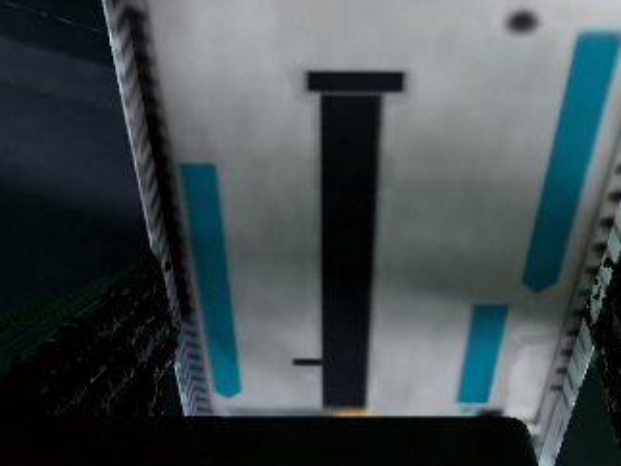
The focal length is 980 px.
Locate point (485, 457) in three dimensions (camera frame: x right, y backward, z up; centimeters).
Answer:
(1.5, -8.6, -2.0)

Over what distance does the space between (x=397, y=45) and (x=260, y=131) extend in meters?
0.03

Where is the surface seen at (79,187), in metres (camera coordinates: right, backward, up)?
(-0.058, -0.248, 0.011)

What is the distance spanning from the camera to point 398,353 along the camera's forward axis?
0.606 feet

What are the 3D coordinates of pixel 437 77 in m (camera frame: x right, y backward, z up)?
(0.018, -0.136, 0.021)

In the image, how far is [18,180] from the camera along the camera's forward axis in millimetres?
247

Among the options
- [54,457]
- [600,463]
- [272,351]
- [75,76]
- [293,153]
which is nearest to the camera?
[54,457]

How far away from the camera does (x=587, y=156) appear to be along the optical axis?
0.480 ft

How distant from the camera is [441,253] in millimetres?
163

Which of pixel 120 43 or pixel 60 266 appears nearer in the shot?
pixel 120 43

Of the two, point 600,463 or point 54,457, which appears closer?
point 54,457

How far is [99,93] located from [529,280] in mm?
101

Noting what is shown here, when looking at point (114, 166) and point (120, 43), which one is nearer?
point (120, 43)

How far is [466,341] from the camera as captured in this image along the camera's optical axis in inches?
7.15

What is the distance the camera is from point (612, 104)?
0.14 m

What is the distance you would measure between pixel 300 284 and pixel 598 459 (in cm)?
23.4

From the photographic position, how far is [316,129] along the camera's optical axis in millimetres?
143

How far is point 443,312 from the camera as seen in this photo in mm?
175

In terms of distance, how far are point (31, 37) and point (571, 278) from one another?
0.12 meters

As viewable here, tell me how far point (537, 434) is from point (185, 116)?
0.11 m

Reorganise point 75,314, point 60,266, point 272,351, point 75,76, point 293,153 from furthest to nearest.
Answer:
point 60,266, point 75,76, point 272,351, point 293,153, point 75,314

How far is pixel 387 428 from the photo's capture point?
89 millimetres

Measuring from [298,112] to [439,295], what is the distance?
0.158 feet
